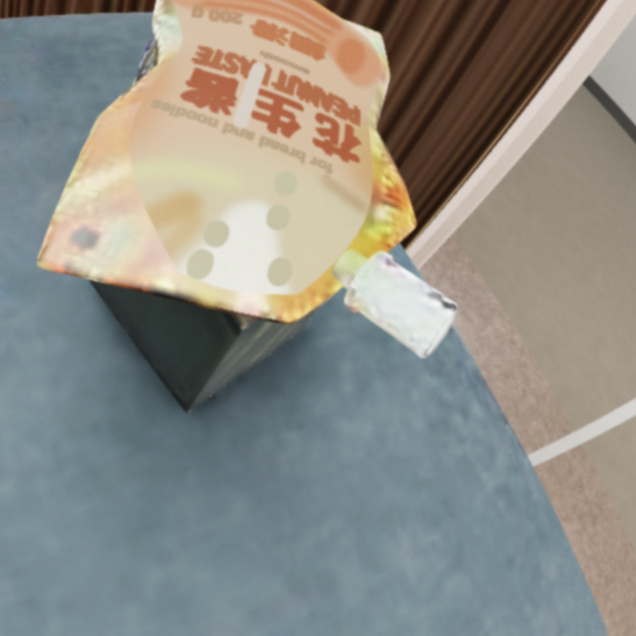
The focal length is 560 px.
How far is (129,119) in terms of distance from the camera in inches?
6.11

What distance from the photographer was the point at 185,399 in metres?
0.271

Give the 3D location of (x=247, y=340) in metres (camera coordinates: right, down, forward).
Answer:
(-0.030, 0.009, 0.233)

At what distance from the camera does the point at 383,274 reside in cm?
14.8

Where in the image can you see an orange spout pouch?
(199, 206)

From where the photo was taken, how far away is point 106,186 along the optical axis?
0.461 feet

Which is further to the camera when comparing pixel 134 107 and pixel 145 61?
pixel 145 61

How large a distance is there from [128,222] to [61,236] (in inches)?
0.72

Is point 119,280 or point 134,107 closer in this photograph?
point 119,280

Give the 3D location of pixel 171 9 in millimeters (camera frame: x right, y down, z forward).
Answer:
(-56, -126, 197)

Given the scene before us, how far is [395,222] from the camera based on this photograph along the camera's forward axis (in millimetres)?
177

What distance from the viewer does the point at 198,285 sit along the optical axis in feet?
0.448

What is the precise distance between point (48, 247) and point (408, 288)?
0.094m

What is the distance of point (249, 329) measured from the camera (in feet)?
0.718

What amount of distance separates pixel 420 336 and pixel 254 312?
43mm

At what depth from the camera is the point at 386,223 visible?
0.573 ft
